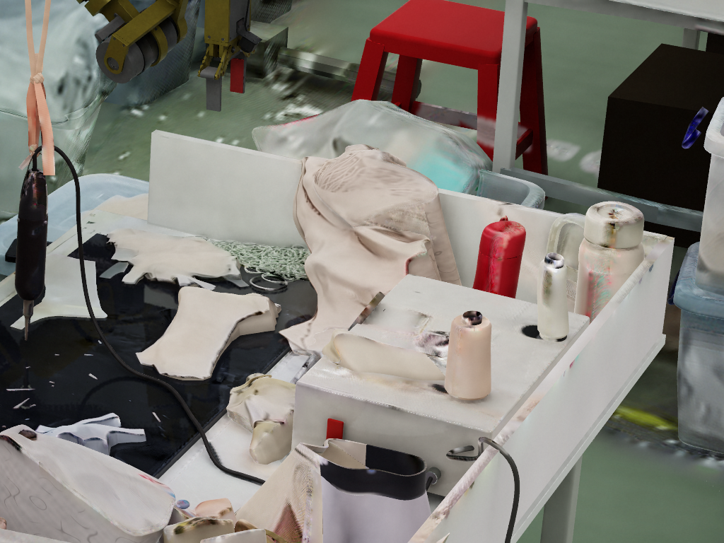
Operator: Compared with the point at (67, 416), is the point at (163, 47) closer to the camera? (yes/no)
Robot: no
Operator: How far does the point at (420, 343) lie from the point of view of this shot? Measure in m. Roughly is fine.
Robot: 3.6 m
Operator: Is the cream fabric scrap seen at (371, 358) more than 8 m from where the picture was taken? (yes/no)
Robot: no
Operator: Estimate how far the cream fabric scrap seen at (371, 358) lies from the point at (302, 399) in the physical scene. Measure in m. Roughly is fine.
Robot: 0.1 m
Operator: In three-dimensional space, how far apart are the point at (67, 416) and the point at (481, 287)? Measure in m. Roughly is fine.
Robot: 0.6 m
Operator: Report the point-to-point distance between the point at (163, 47) and the point at (49, 423). Measure in m. Roughly is fine.
Robot: 0.9 m
Operator: Where along the depth axis is the point at (302, 399), counting from the camera? Measure in m. Roughly is fine.
Robot: 3.5 m
